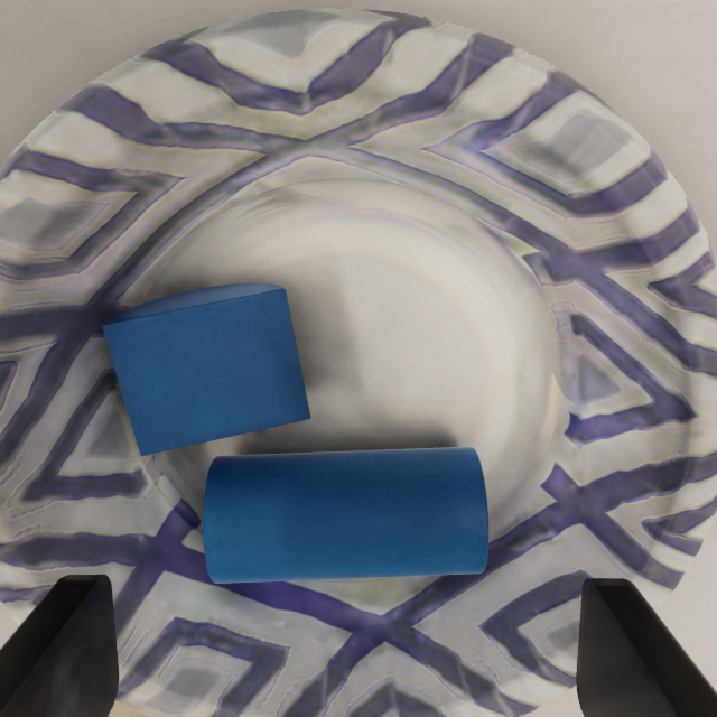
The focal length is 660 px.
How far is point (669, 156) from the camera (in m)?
0.14
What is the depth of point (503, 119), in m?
0.10
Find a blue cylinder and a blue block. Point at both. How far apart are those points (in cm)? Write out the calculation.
Blue cylinder: at (292, 494), depth: about 14.0 cm
Blue block: at (250, 384), depth: about 13.9 cm
Difference in the image plane: about 2.5 cm
Depth difference = 14.0 - 13.9 = 0.1 cm
Distance = sqrt(difference in the image plane^2 + depth difference^2) = sqrt(2.5^2 + 0.1^2) = 2.5 cm
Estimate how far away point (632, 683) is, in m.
0.08
